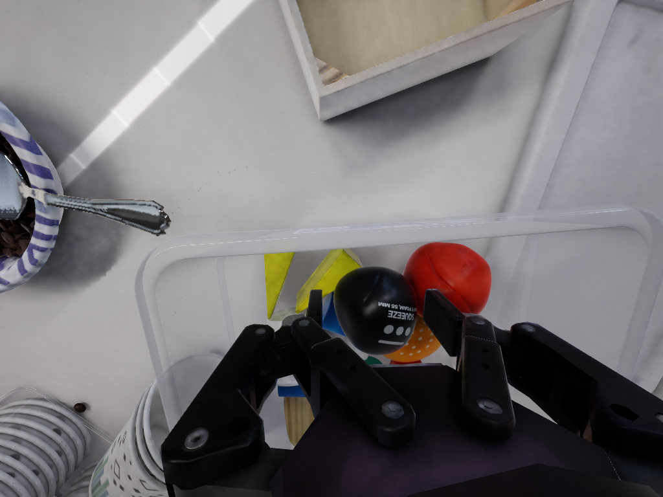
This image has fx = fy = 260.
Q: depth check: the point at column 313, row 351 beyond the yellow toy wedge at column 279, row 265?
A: no
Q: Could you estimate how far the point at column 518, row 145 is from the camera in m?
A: The camera is separated from the point at column 518, row 145 by 0.201 meters.
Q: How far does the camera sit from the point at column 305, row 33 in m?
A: By my estimate, the point at column 305, row 33 is 0.123 meters from the camera.
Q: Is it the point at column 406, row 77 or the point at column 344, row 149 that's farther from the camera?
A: Comparing the point at column 344, row 149 and the point at column 406, row 77, the more distant object is the point at column 344, row 149.
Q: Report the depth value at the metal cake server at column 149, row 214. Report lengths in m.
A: By my estimate, the metal cake server at column 149, row 214 is 0.138 meters from the camera.
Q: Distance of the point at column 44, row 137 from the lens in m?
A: The distance between the lens and the point at column 44, row 137 is 0.189 meters.
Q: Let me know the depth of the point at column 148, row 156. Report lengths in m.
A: The distance between the lens and the point at column 148, row 156 is 0.195 meters.
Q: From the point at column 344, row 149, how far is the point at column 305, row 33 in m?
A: The straight-line distance between the point at column 344, row 149 and the point at column 305, row 33 is 0.082 meters.
